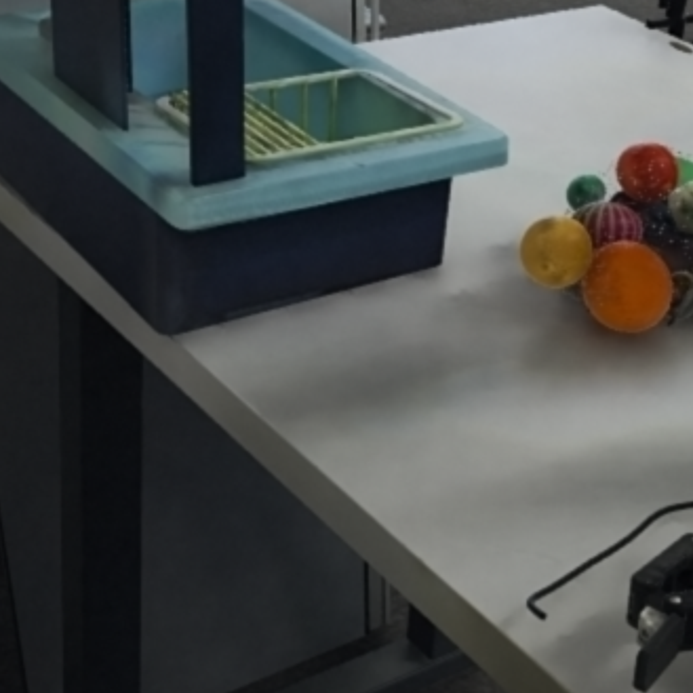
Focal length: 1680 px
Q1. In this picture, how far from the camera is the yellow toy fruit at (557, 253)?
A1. 1123 millimeters

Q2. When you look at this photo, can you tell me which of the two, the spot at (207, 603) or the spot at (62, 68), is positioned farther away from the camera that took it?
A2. The spot at (207, 603)

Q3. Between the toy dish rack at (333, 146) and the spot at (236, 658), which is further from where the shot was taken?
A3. The spot at (236, 658)

